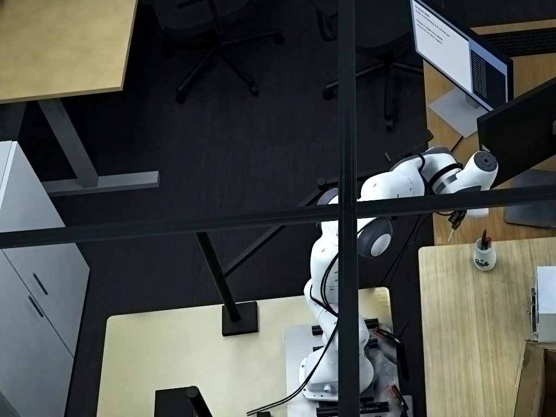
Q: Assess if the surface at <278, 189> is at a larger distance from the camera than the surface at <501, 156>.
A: yes
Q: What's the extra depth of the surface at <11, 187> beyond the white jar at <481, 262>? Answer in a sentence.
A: The distance from the camera to the surface at <11, 187> minus the distance to the white jar at <481, 262> comes out to 2 feet.
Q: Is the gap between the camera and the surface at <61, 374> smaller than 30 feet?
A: yes
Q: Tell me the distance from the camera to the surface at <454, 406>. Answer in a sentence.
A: The range from the camera to the surface at <454, 406> is 10 feet.
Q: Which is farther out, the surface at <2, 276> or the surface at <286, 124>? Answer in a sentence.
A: Measured from the camera, the farther of the surface at <2, 276> and the surface at <286, 124> is the surface at <286, 124>.
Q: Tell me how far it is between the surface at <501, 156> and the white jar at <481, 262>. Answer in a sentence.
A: Between the surface at <501, 156> and the white jar at <481, 262>, the distance is 1 foot.
